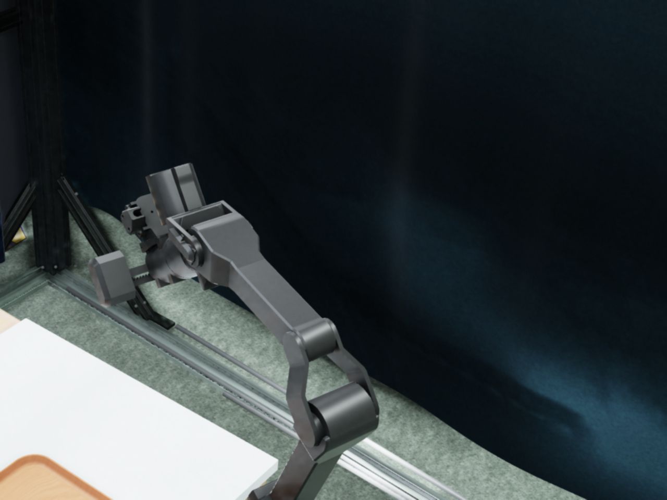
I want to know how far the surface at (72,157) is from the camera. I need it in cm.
328 centimeters
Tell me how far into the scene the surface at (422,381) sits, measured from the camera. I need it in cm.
279 centimeters
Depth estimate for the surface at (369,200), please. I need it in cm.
267 centimeters
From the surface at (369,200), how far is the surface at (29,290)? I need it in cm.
92 centimeters
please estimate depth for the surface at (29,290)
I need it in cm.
305 centimeters
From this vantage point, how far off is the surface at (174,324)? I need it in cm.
295 centimeters
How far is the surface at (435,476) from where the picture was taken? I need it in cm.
266 centimeters
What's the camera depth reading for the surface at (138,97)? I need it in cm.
302 centimeters
